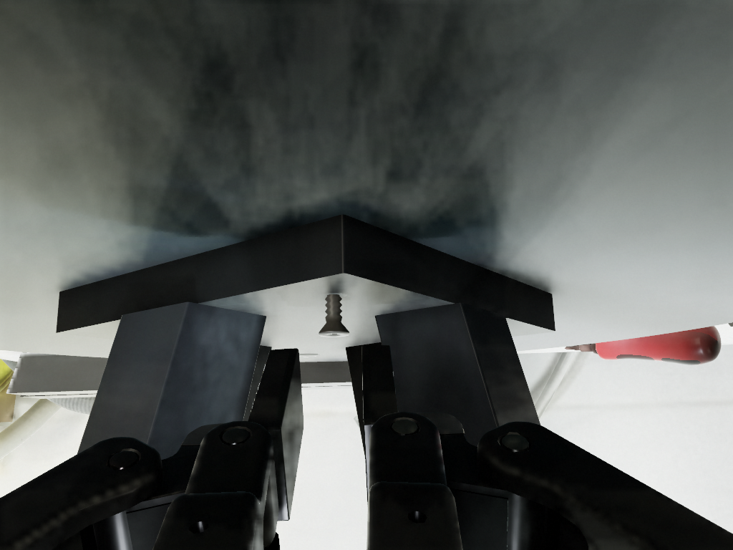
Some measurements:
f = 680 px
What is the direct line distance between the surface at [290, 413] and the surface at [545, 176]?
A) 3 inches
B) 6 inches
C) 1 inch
A)

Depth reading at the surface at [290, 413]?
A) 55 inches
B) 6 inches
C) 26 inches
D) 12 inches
B)

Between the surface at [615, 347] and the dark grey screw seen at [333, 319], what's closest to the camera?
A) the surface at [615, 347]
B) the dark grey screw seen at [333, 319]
B)

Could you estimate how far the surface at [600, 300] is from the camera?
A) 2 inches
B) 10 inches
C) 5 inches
B)

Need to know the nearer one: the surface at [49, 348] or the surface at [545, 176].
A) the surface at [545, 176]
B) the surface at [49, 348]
A)

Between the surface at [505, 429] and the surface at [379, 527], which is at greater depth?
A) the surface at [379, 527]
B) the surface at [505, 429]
B)

